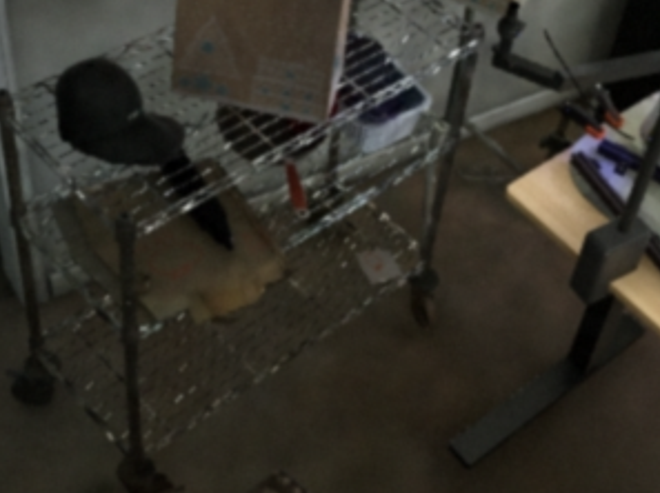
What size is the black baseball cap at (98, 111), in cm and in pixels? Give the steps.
Real size ≈ 21.3 cm
Edge pixels: (67, 68), (136, 162)
Size in the image = sqrt((136 - 67)^2 + (162 - 68)^2) = 117 px
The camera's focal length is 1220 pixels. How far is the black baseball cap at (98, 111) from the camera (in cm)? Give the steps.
Depth = focal length * real size / size in the image = 1220 * 21.3 / 117 = 222.1 cm
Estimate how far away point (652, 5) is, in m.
3.544
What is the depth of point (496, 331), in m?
3.339
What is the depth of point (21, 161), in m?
2.756
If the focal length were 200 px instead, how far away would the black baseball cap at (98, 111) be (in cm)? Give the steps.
Depth = focal length * real size / size in the image = 200 * 21.3 / 117 = 36.4 cm
